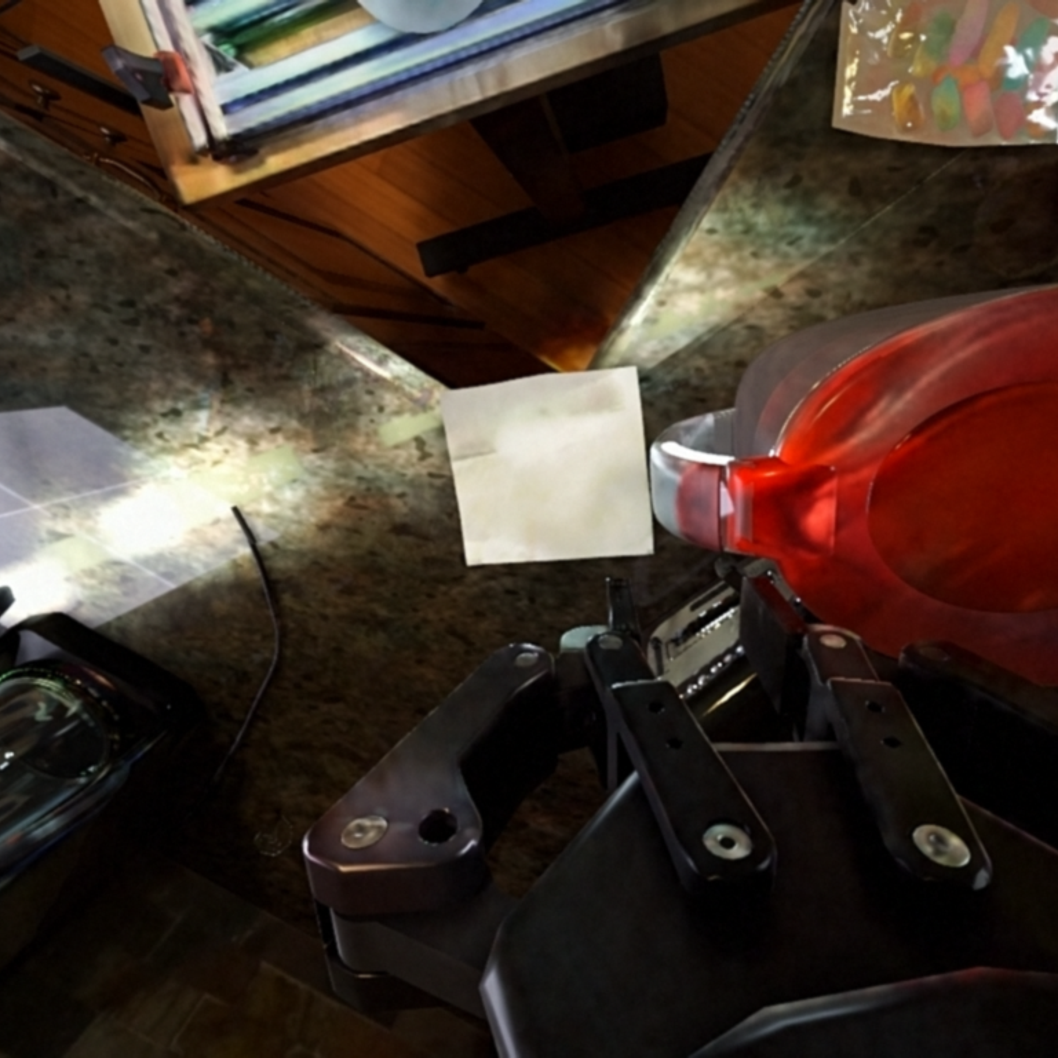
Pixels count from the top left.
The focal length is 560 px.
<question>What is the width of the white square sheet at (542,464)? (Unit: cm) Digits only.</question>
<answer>16.0</answer>
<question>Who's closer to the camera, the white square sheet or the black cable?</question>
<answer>white square sheet</answer>
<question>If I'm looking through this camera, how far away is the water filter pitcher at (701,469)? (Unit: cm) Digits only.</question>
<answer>20.9</answer>
